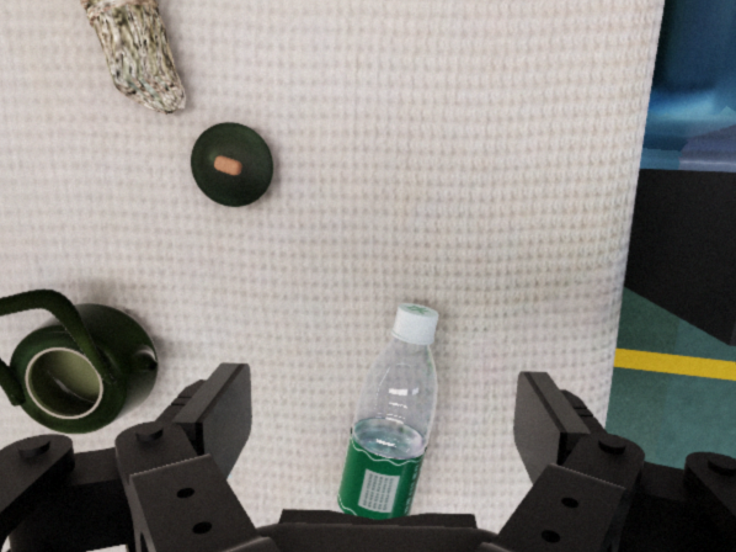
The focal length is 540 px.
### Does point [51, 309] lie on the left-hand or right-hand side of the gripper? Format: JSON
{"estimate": "left"}

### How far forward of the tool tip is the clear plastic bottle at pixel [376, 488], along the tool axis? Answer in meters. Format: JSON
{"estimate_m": 0.218}

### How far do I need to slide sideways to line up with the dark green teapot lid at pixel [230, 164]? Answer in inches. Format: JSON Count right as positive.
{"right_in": -4.5}

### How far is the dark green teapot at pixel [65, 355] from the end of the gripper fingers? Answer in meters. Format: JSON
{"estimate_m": 0.397}

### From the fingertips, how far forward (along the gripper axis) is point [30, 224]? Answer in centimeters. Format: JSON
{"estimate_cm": 28.4}

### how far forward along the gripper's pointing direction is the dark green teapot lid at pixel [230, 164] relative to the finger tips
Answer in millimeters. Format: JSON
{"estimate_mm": 255}

